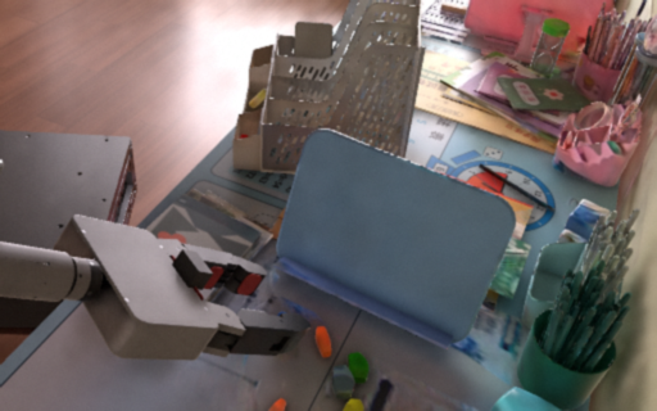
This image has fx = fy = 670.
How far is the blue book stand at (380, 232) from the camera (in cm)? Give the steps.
Actual size ≈ 30.8 cm
Endpoints: (290, 194), (492, 281)
Apparent size = √((492 − 290)² + (281 − 194)²) = 220 px
Depth = focal length × actual size / apparent size = 670 × 30.8 / 220 = 93.8 cm
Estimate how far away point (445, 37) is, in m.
1.62
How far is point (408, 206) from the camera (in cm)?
89.8
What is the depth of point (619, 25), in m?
1.36
